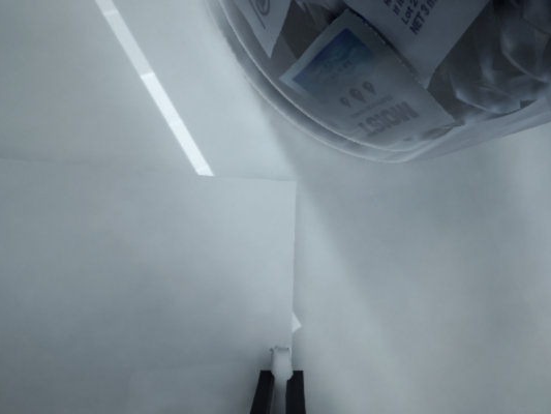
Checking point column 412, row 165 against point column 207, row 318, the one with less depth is point column 207, row 318.
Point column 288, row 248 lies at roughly 12.6 cm from the camera.
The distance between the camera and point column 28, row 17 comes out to 11.3 cm.
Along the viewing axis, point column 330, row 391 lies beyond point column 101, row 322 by 2.2 cm.
